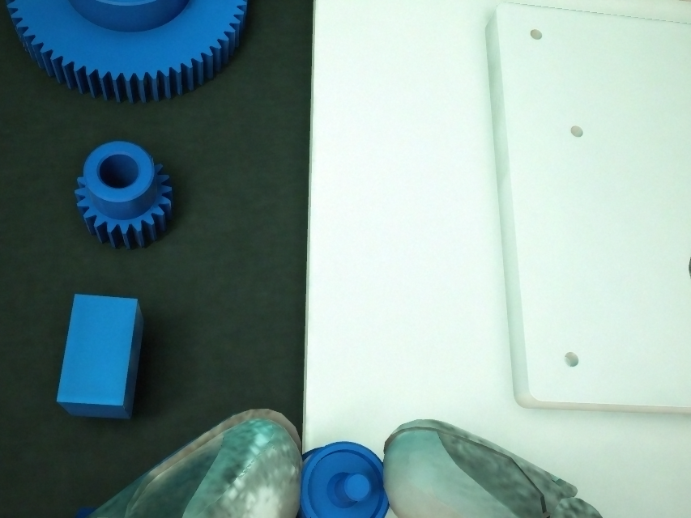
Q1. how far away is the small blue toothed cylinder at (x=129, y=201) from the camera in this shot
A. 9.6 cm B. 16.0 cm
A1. B. 16.0 cm

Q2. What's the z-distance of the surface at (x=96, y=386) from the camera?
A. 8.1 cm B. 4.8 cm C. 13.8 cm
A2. C. 13.8 cm

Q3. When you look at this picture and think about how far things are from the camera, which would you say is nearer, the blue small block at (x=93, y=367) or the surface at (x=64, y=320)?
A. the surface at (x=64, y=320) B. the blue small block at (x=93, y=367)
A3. B. the blue small block at (x=93, y=367)

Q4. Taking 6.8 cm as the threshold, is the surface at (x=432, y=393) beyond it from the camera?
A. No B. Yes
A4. B. Yes

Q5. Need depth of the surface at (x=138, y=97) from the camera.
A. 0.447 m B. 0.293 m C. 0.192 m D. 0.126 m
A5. C. 0.192 m

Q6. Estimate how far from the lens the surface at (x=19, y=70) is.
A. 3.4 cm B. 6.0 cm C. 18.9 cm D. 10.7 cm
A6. C. 18.9 cm

